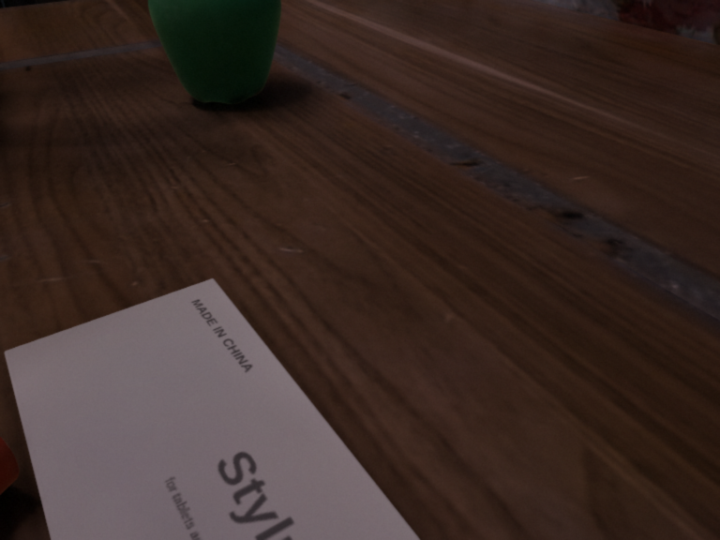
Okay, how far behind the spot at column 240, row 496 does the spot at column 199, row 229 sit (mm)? 118
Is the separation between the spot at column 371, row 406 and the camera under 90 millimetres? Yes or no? No
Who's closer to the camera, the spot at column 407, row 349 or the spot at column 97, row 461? spot at column 97, row 461
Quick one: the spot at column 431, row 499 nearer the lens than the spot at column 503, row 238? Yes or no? Yes
